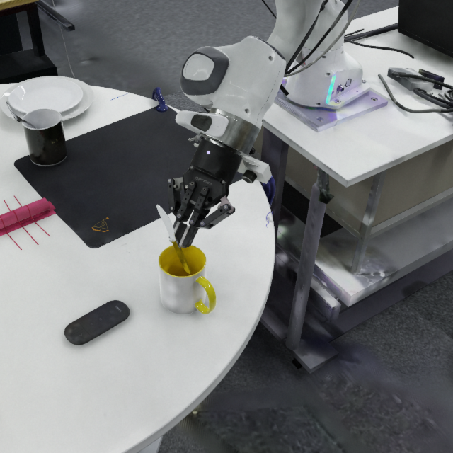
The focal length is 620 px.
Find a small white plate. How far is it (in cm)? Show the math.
Position in the image: (27, 99)
Edges: (8, 97), (82, 94)
Size in the image = √((82 − 8)² + (97 − 94)²) = 74 px
Actual size ≈ 18.9 cm
Distance = focal length × actual size ÷ size in the image = 620 × 18.9 ÷ 74 = 158.4 cm
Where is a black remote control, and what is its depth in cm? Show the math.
Position in the image: (86, 333)
Edges: (67, 339), (126, 305)
Size in the image = √((126 − 67)² + (339 − 305)²) = 68 px
Actual size ≈ 11.9 cm
Distance = focal length × actual size ÷ size in the image = 620 × 11.9 ÷ 68 = 108.5 cm
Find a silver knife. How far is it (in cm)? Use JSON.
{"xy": [182, 258], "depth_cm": 104.3}
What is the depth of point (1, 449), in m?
0.89
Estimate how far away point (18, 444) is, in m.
0.90
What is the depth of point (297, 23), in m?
1.02
